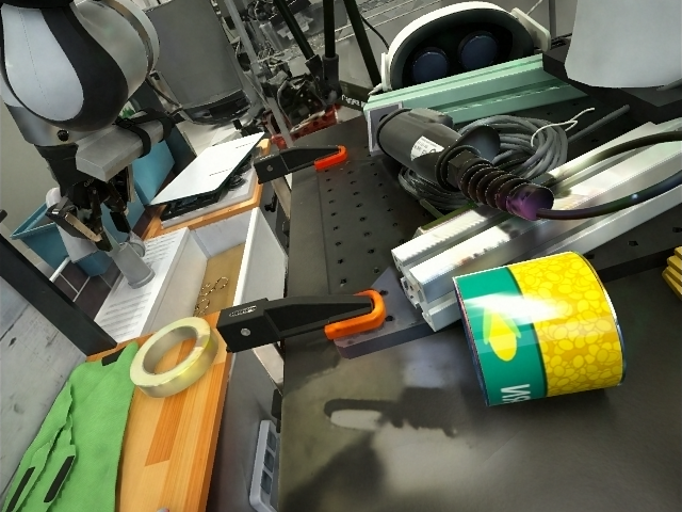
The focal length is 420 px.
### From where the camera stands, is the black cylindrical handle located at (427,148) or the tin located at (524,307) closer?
the tin

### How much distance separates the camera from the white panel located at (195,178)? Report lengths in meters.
0.997 metres

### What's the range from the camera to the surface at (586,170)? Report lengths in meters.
0.255 metres

